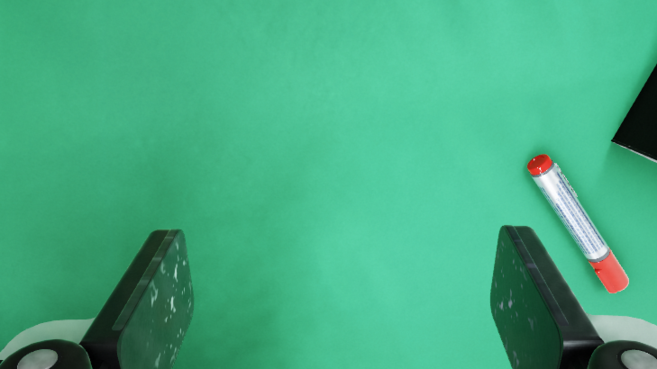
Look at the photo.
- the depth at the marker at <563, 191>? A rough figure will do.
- 38 centimetres
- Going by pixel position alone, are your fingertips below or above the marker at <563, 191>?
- below
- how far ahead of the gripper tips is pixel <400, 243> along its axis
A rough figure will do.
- 23 centimetres
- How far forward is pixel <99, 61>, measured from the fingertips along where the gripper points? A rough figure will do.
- 22 centimetres
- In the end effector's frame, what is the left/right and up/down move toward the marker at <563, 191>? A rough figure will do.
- 15 centimetres right, 9 centimetres down
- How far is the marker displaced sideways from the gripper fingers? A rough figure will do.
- 15 centimetres right
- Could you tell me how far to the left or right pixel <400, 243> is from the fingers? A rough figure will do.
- 4 centimetres right
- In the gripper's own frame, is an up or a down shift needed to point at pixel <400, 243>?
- down
